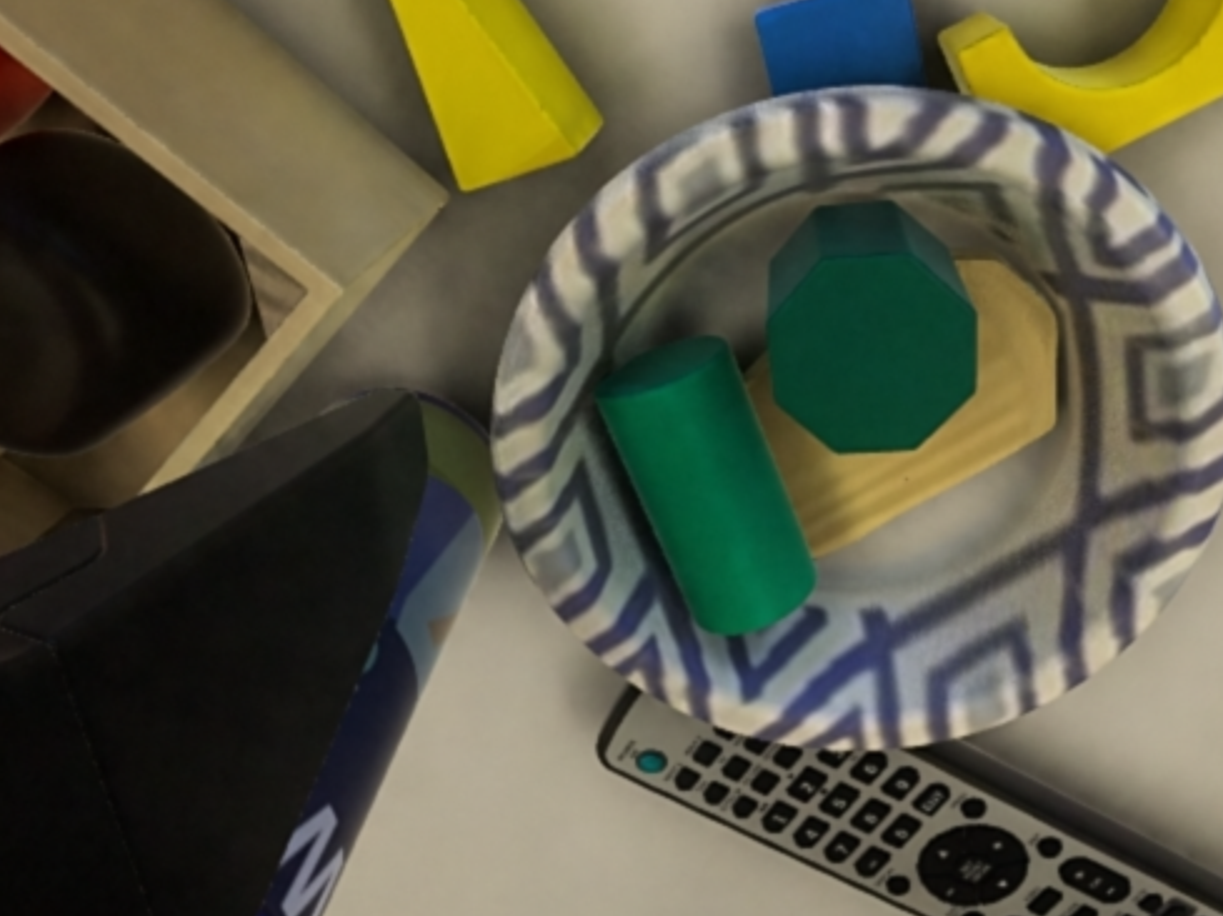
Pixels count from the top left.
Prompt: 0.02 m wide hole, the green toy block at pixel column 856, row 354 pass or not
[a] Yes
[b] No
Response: b

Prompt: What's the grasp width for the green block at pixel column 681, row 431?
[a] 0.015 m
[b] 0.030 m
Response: b

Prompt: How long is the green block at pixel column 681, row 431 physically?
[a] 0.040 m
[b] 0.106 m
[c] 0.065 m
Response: c

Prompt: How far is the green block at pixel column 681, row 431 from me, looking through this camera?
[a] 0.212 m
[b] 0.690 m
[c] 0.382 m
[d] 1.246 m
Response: a

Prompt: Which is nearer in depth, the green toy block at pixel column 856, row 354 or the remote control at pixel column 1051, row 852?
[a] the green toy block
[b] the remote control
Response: a

